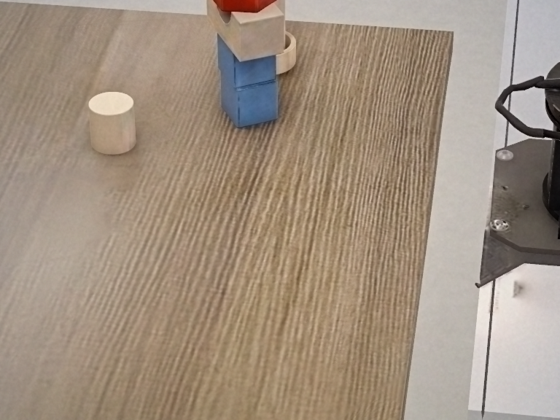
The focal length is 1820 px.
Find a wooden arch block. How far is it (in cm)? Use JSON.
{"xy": [266, 30], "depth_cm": 112.1}
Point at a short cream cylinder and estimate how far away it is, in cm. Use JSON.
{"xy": [117, 106], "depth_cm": 113.7}
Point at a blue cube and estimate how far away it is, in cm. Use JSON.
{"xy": [265, 107], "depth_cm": 117.0}
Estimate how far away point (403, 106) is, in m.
1.194
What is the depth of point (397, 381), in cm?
96.2
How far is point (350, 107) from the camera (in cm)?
119.3
